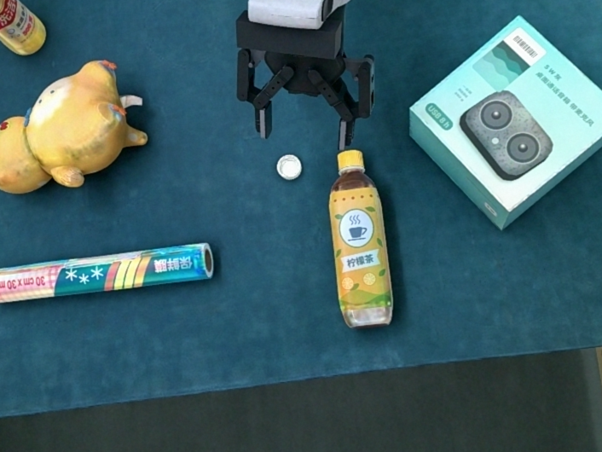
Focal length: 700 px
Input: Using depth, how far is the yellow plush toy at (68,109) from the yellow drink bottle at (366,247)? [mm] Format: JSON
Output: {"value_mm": 392}
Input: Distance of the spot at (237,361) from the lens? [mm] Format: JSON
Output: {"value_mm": 854}
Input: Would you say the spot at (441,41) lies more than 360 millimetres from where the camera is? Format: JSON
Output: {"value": true}
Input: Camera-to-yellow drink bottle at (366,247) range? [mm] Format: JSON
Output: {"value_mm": 795}
